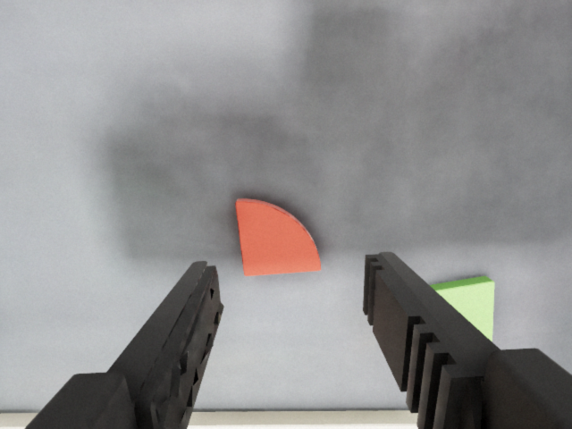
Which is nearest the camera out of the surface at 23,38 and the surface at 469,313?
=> surface at 23,38
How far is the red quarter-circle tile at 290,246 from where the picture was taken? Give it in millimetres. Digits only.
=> 92
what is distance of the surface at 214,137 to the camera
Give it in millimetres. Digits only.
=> 87
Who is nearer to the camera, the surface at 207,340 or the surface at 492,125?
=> surface at 207,340
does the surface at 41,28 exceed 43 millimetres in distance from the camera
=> Yep.
